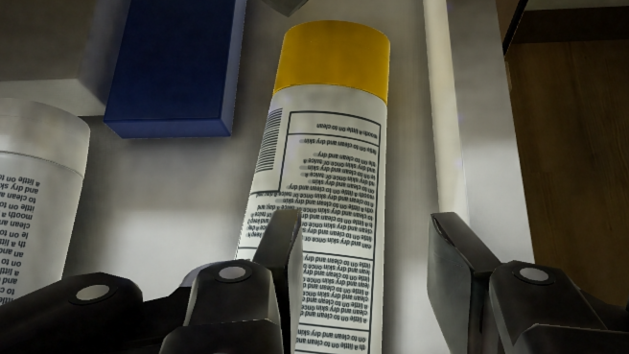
depth of the blue carton at (161,98)
Roughly is fine.
Answer: That's 19 centimetres.
The spot at pixel (335,251) or the spot at pixel (395,191): which one is farther away from the camera?
Answer: The spot at pixel (395,191) is further away.
Work out whether the spot at pixel (253,22) or the spot at pixel (129,335) is the more distant one.
Answer: The spot at pixel (253,22) is the more distant one.
Tell me how far into the scene the spot at pixel (345,235) sits, measured from the camera. Roughly is fine.
Answer: It's about 15 centimetres away.
Give me the range from the camera to the spot at pixel (80,29). Roughly is fine.
Answer: Its depth is about 19 centimetres.
How far into the scene is the spot at pixel (2,151), counting from the camera? Roughly is fine.
Answer: About 16 centimetres from the camera.
